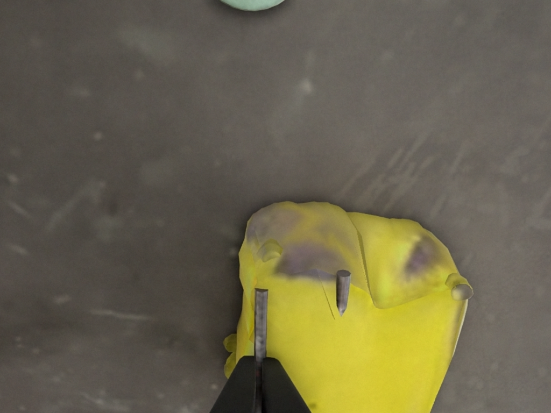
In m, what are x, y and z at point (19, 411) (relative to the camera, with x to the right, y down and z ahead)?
(-0.074, 0.059, 0.140)

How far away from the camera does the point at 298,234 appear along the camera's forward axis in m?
0.105

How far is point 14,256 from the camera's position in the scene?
0.120 metres

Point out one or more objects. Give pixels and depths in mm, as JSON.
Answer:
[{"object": "grey pointed rod", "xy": [342, 276], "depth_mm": 97}]

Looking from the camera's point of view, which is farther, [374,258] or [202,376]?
[202,376]

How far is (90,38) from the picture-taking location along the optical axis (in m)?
0.101

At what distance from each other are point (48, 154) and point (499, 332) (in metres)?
0.123

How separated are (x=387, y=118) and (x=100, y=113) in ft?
0.208

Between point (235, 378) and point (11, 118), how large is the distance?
7.4cm

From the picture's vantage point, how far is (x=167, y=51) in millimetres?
102

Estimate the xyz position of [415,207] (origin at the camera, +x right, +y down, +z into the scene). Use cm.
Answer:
(3.4, 0.0, 11.7)

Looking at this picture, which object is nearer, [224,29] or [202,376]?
[224,29]

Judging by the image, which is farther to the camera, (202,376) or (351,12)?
(202,376)

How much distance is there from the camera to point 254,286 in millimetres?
100

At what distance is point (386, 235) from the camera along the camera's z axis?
0.113m

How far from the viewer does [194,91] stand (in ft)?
0.345

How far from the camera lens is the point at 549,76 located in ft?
0.345

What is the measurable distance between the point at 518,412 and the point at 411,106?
100 mm
